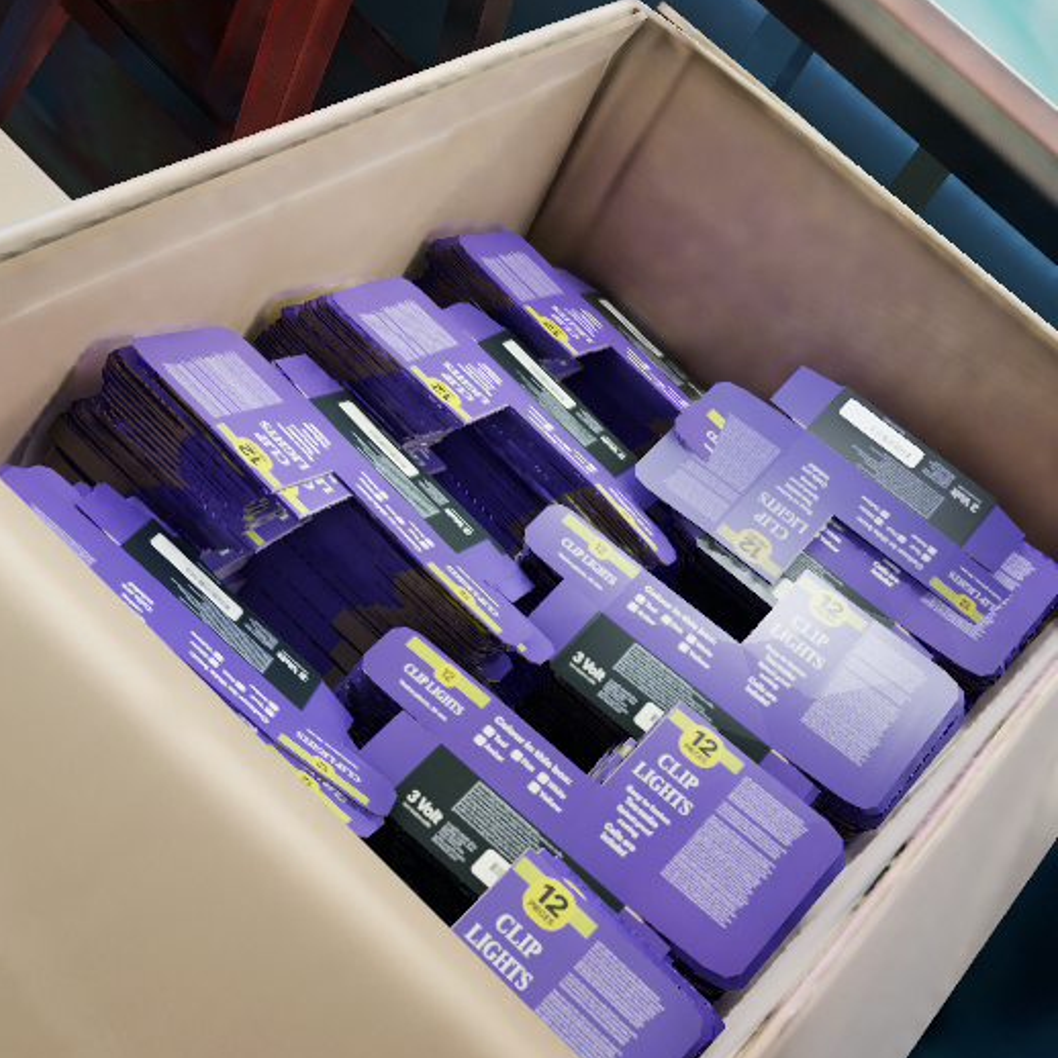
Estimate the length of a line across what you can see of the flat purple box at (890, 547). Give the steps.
True span ≈ 17.0 cm
Endpoints: (725, 422), (984, 618)
Span in pixels = √((984 − 725)² + (618 − 422)²) = 325 px
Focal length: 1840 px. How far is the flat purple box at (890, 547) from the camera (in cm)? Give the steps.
Distance = focal length × true span ÷ span in pixels = 1840 × 17.0 ÷ 325 = 96.2 cm
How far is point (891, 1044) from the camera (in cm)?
80.3
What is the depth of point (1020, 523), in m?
1.026
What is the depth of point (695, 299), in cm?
108.8
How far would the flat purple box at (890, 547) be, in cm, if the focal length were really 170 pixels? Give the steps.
Distance = focal length × true span ÷ span in pixels = 170 × 17.0 ÷ 325 = 8.9 cm
